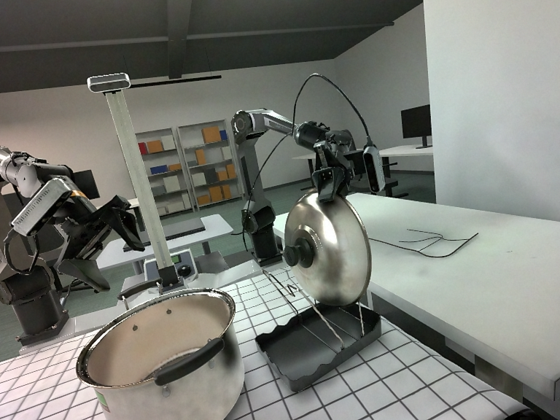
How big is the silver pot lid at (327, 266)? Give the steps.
Actual size ≈ 17.5 cm
Edges: (327, 201), (327, 304)
Size in pixels = 304 − 201 = 103 px
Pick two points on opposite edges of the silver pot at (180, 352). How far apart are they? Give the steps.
Actual size ≈ 22.9 cm
Edges: (83, 348), (238, 348)
Size in pixels = 238 − 83 = 155 px
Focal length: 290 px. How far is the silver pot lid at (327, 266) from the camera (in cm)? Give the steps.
Depth = focal length × actual size / size in pixels = 290 × 17.5 / 103 = 49.3 cm
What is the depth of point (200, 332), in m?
0.561
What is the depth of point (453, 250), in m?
0.779
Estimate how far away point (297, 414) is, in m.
0.400
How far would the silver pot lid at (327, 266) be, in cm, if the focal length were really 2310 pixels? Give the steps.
Depth = focal length × actual size / size in pixels = 2310 × 17.5 / 103 = 392.5 cm
